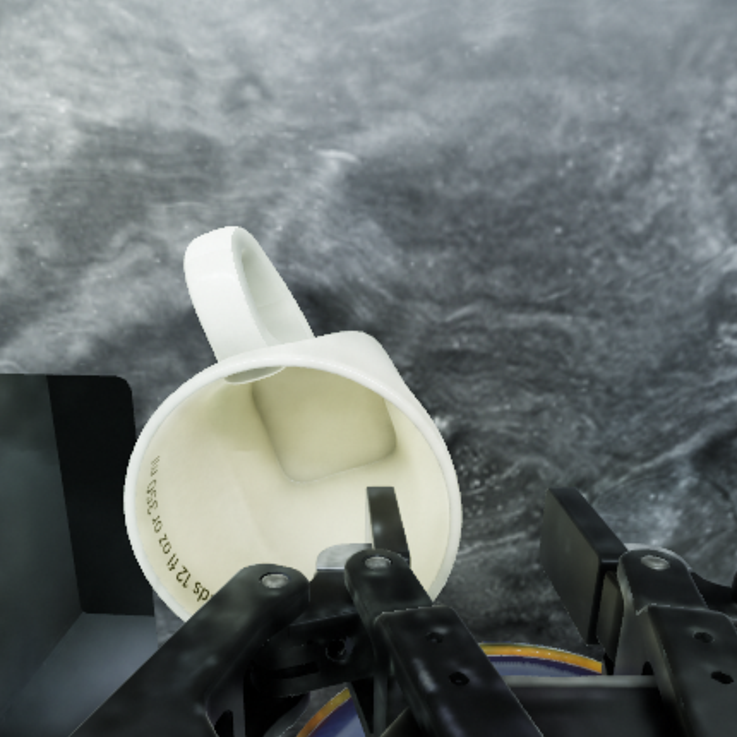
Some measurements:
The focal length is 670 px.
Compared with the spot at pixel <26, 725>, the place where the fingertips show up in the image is higher.
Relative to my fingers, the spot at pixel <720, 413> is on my right.
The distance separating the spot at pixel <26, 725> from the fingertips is 398 mm.
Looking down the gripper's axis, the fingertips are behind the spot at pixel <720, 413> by 110 mm.
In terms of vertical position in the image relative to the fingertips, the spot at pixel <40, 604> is further down.
